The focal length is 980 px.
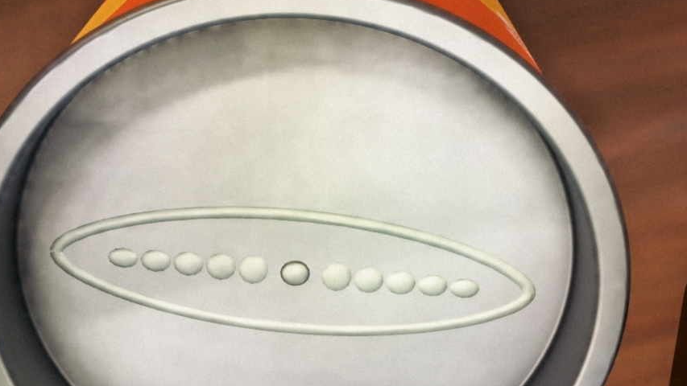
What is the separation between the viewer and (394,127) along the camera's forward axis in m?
0.096

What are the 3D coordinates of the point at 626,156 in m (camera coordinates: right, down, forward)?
(0.044, -0.006, 0.152)

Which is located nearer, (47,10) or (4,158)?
(4,158)

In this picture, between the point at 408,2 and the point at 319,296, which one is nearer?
the point at 408,2

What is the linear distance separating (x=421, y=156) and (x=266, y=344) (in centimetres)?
2.8

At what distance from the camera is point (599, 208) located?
92 millimetres

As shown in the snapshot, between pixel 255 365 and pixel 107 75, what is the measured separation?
3.6cm

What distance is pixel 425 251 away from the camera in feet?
0.335

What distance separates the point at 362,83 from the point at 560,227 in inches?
1.02

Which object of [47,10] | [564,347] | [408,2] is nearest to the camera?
[408,2]

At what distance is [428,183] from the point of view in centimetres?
9.9

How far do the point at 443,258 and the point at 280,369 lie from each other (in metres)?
0.022

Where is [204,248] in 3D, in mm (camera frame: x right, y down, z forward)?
(-14, 6, 102)

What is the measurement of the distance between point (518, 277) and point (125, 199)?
42 mm

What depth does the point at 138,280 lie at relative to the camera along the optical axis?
0.103 m

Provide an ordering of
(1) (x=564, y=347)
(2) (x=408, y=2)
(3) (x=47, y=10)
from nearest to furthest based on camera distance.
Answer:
1. (2) (x=408, y=2)
2. (1) (x=564, y=347)
3. (3) (x=47, y=10)

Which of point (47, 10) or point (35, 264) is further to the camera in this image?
point (47, 10)

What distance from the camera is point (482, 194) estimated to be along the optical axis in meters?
0.099

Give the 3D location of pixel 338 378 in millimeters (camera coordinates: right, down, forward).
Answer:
(-1, 21, 109)

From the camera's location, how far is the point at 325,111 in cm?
9.5

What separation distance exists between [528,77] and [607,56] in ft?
0.211

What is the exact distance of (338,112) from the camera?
95 mm

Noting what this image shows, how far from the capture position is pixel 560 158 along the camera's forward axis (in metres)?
0.090
